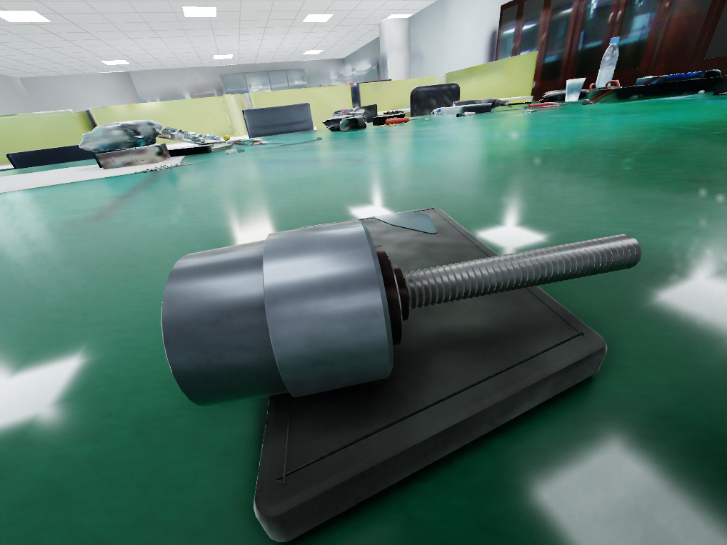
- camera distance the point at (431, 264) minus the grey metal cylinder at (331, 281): 5.8 centimetres.
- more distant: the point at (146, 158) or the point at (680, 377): The point at (146, 158).
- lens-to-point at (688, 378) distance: 6.5 centimetres.
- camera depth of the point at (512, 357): 6.2 centimetres.
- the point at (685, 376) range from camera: 6.6 centimetres.
